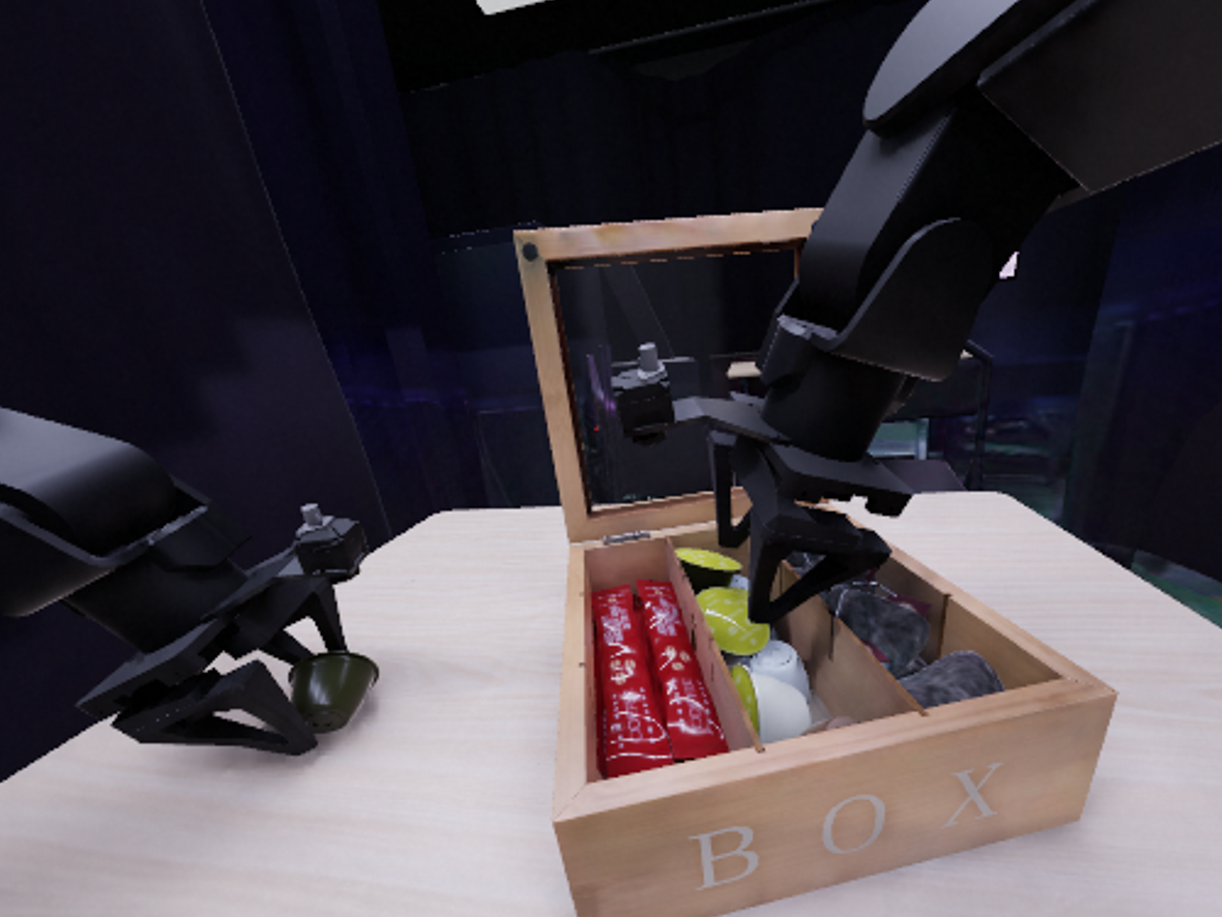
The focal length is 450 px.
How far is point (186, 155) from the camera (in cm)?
101.6
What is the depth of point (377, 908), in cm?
20.5
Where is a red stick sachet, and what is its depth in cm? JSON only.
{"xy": [663, 617], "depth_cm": 32.0}
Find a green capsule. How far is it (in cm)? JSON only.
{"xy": [326, 703], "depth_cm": 29.1}
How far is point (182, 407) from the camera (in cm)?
95.8
